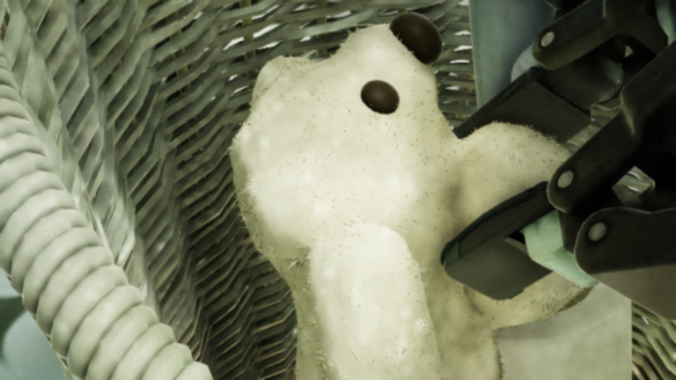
### Which of these is closer to the viewer: the spot at 208,166 or the spot at 338,92?
The spot at 338,92.

### Determine the distance from the spot at 79,191 to the spot at 297,3. I need it in cm. A rough figure will do. Don't use digits.
Thirteen centimetres.

### Can you see whether the spot at 494,20 or the spot at 619,201 is farther from the camera?
The spot at 494,20.

